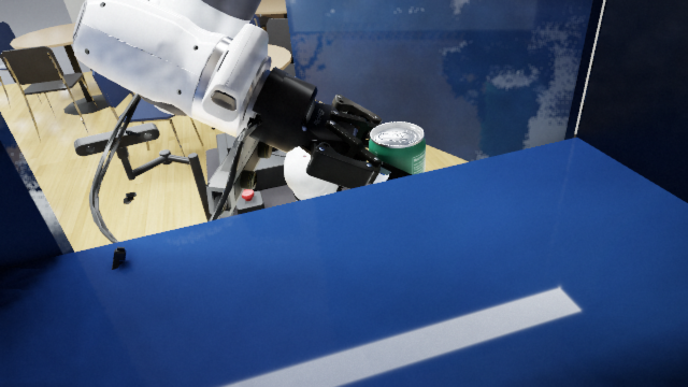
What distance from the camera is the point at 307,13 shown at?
665 millimetres

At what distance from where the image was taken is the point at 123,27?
41.1 cm

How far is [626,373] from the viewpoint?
226mm

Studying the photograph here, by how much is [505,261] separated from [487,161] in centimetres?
12.8

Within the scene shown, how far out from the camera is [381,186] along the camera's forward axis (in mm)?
382

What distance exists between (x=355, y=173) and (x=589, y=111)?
0.211 meters

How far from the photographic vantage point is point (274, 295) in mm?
289

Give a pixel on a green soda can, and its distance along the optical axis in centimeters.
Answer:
(406, 157), 45.2 centimeters

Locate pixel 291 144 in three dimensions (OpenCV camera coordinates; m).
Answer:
(-0.051, -0.048, 0.451)

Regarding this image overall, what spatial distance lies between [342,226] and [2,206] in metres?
0.231

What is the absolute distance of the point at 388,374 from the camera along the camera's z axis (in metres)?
0.236

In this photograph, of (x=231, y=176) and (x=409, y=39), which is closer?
(x=231, y=176)

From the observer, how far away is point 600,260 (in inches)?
11.44

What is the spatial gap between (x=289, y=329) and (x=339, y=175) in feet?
0.625

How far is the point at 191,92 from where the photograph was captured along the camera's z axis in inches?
16.76

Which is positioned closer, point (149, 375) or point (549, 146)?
point (149, 375)

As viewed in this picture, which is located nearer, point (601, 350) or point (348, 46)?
point (601, 350)

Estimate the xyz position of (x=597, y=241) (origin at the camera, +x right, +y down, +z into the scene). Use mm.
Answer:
(167, 32, 306)
